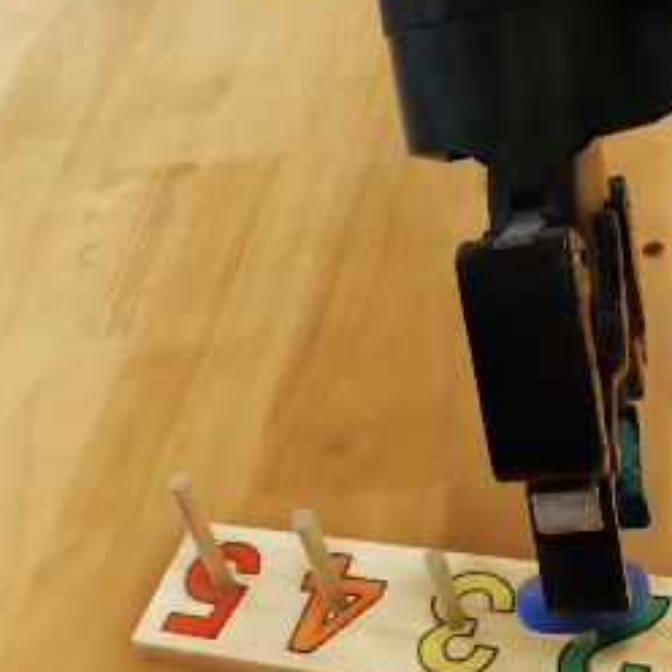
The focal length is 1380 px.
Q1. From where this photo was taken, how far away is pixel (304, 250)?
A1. 24.3 inches

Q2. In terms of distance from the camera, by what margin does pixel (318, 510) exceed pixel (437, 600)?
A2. 3.0 inches

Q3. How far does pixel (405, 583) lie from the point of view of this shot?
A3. 17.4 inches

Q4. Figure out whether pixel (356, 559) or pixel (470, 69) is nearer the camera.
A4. pixel (470, 69)

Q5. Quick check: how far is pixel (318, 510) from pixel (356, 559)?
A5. 1.6 inches

